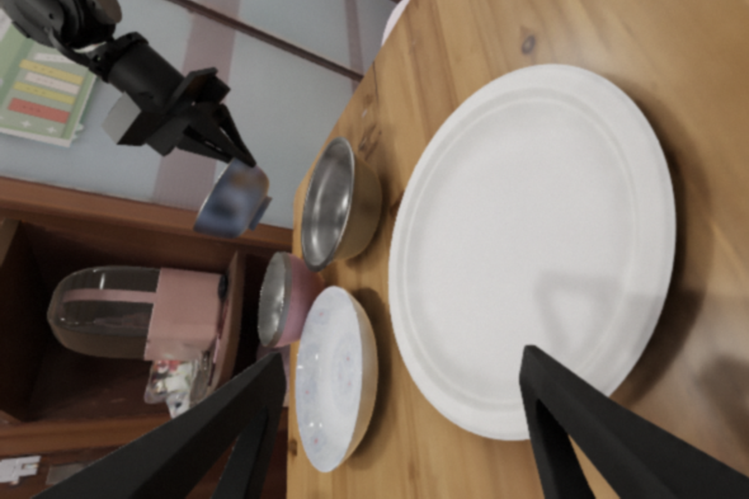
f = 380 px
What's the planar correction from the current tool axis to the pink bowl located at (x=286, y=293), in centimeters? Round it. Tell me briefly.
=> Move 14 cm to the left and 17 cm down.
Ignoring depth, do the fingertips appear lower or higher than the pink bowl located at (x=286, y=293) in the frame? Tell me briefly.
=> The fingertips are lower in the frame.
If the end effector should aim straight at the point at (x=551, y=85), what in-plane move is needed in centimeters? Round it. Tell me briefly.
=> You'd go 8 cm to the right and 7 cm up.
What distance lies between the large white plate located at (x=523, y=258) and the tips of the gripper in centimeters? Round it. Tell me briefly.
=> Close to 15 cm.
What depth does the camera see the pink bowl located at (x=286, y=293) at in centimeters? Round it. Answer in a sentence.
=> The camera is 45 cm from the pink bowl located at (x=286, y=293).
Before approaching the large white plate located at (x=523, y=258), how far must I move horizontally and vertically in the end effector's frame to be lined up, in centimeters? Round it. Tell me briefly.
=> Go 8 cm to the right and 3 cm down.
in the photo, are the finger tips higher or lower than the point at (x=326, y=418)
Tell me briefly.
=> In the photo, the finger tips appear higher than the point at (x=326, y=418).
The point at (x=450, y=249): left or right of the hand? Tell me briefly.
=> Easy: right.
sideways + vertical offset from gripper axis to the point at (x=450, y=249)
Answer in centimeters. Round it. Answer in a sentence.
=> It's 4 cm to the right and 6 cm down in the gripper's frame.
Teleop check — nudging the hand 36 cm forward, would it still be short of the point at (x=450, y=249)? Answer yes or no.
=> No.
